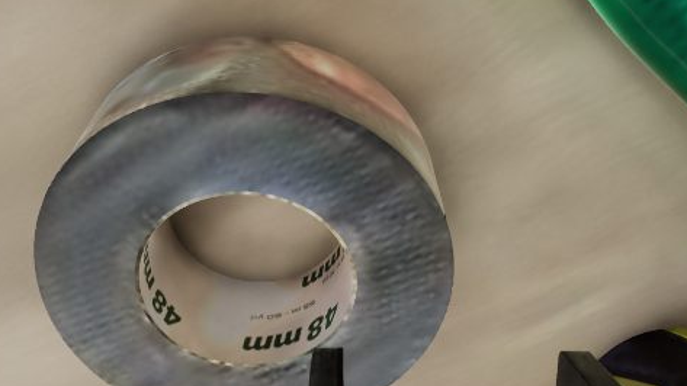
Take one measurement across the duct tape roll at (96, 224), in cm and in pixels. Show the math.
Actual span ≈ 13.2 cm
Opposite edges: (34, 266), (440, 197)
Span in the image = √((440 - 34)² + (266 - 197)²) = 412 px
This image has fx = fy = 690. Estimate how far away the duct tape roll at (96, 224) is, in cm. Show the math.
Depth = focal length × actual span / span in the image = 690 × 13.2 / 412 = 22.1 cm
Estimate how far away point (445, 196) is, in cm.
27.1
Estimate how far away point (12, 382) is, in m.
0.320
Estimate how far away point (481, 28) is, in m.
0.237
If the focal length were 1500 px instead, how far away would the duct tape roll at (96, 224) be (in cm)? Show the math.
Depth = focal length × actual span / span in the image = 1500 × 13.2 / 412 = 48.1 cm
